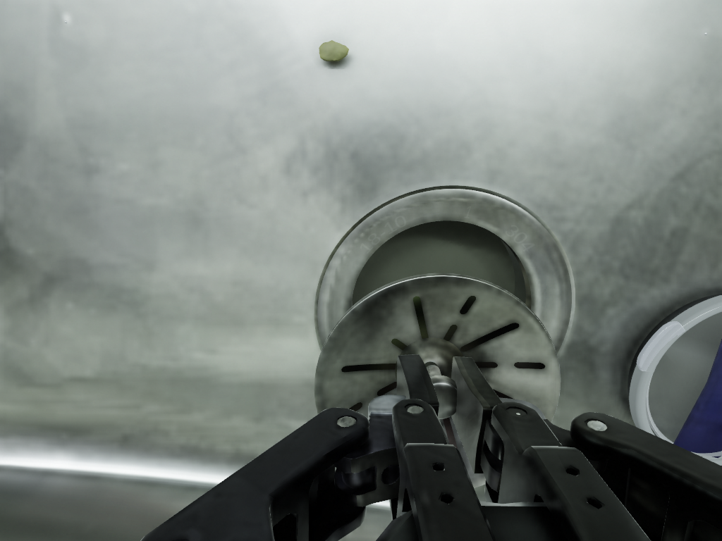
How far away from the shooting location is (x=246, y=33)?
17.8cm

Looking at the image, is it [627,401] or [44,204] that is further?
[627,401]

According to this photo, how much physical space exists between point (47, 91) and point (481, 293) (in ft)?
0.59

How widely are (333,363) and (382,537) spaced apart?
79 mm

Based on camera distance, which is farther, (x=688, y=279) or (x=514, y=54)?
(x=688, y=279)

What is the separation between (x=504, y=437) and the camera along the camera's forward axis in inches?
4.51

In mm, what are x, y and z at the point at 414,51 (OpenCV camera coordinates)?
(21, -85, 181)

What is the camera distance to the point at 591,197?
0.655 ft

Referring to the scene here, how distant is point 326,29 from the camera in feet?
0.58

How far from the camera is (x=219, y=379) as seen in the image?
0.23 metres

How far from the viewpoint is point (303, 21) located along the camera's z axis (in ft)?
0.58

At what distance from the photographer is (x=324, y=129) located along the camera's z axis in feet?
0.62

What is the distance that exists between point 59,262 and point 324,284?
0.12m

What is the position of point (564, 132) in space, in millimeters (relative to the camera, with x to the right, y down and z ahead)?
(83, -57, 191)

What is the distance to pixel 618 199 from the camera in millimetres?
200

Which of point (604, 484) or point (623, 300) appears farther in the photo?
point (623, 300)

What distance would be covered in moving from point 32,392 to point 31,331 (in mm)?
32

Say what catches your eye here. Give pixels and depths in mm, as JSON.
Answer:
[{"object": "food scrap", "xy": [334, 54], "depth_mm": 176}]
